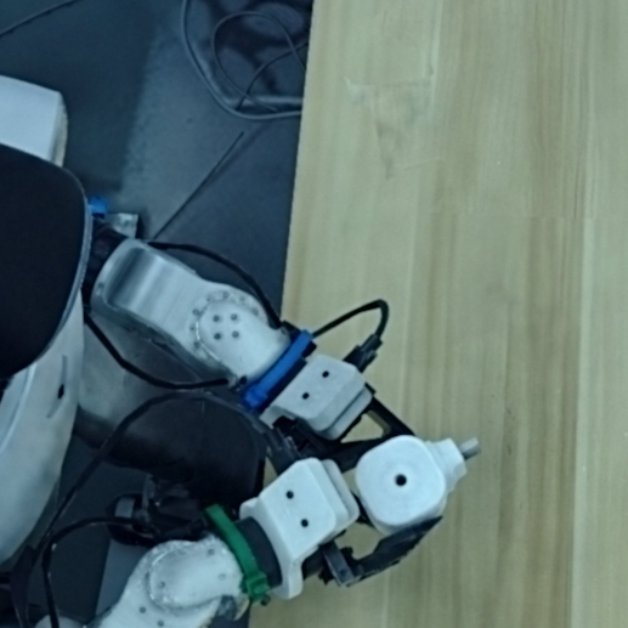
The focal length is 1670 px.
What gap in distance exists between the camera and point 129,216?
76.65 inches

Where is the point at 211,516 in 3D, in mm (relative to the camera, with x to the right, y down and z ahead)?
(-65, 129, 1075)

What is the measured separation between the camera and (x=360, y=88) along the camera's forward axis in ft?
4.631

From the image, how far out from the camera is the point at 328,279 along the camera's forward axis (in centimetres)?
135.7

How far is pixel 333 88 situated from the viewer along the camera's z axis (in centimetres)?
141.3

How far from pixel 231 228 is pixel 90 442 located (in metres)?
0.748

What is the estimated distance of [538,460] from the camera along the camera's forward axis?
1297 mm

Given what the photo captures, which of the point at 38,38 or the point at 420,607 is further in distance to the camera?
the point at 38,38

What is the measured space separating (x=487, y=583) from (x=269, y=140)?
3.184 ft

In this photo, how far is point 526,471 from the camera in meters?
1.295

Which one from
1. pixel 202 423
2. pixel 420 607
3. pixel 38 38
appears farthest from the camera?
pixel 38 38

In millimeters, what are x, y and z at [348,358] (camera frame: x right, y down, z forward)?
(23, 30, 1113)

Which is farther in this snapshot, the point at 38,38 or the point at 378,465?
the point at 38,38

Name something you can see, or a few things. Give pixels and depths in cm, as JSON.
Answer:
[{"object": "white mosquito repellent heater", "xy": [428, 464], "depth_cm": 110.4}]

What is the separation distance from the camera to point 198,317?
1.139 metres

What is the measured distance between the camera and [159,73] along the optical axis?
216.2 cm

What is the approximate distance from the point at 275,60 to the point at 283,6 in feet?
0.227

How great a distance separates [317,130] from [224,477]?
326 millimetres
